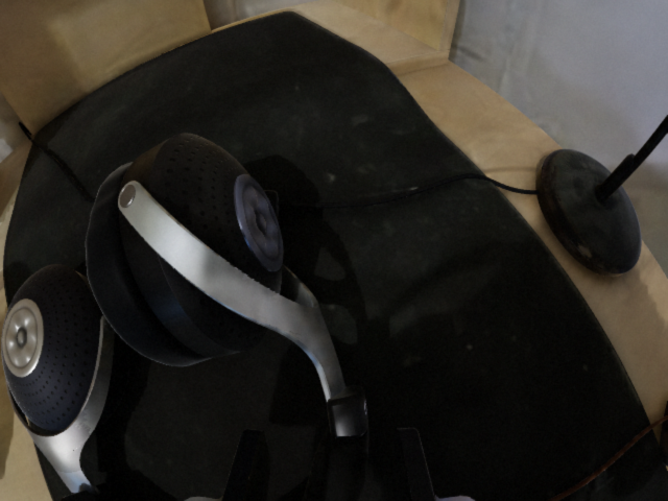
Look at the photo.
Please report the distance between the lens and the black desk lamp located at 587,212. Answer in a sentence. The depth is 17.5 centimeters.
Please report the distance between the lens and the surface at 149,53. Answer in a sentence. The depth is 30.0 centimeters.
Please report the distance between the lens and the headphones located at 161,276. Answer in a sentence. The depth is 8.4 centimeters.
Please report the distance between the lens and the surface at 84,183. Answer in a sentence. The depth is 19.2 centimeters.
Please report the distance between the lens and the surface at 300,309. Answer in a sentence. The depth is 10.2 centimeters.
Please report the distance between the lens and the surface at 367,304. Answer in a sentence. The depth is 16.8 centimeters.
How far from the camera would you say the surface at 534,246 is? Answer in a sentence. It's 18.2 centimeters away.
